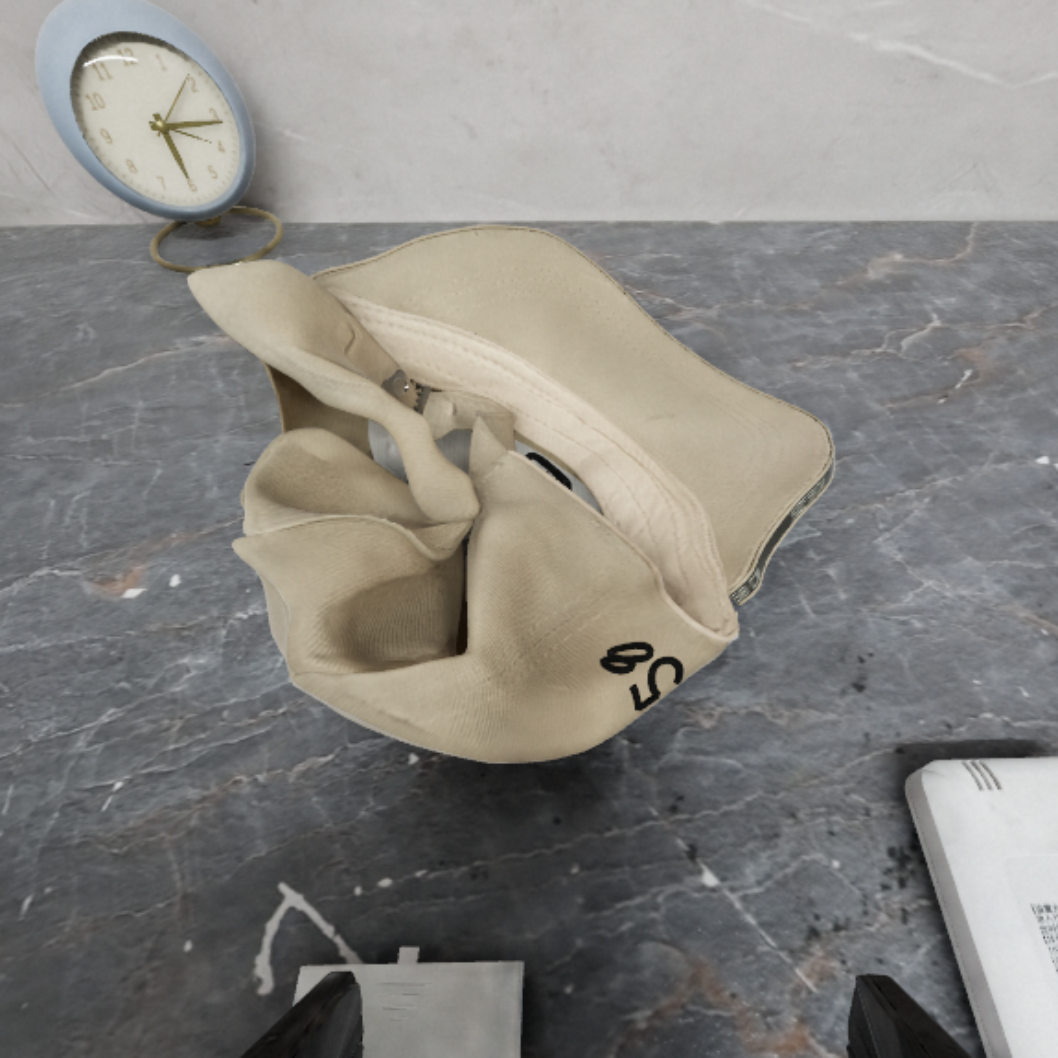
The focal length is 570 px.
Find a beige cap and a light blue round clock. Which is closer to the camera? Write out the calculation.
Beige cap: pixel (400, 438), depth ≈ 17.6 cm
Light blue round clock: pixel (164, 151), depth ≈ 28.2 cm
Compare the depths: 17.6 < 28.2
Answer: beige cap
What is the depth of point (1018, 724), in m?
0.185
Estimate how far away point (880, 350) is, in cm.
28.9
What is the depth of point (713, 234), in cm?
34.9
